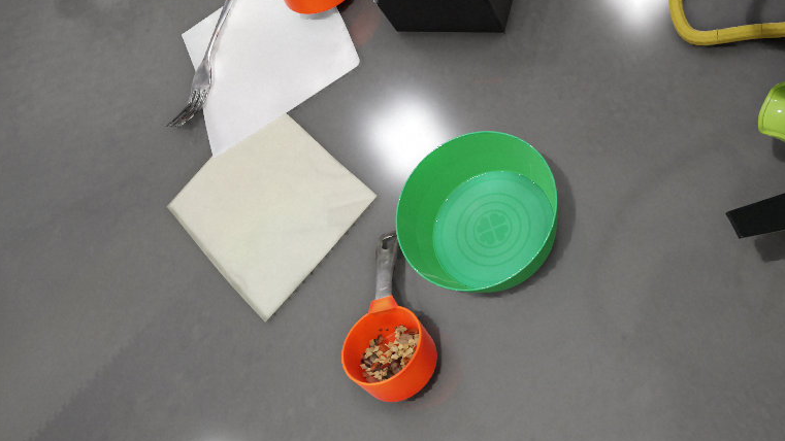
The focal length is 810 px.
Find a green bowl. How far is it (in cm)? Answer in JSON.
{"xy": [499, 214], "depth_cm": 60.5}
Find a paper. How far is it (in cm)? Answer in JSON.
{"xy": [256, 185], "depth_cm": 70.6}
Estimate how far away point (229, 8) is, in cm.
79.3
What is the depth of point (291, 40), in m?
0.751
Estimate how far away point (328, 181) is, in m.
0.679
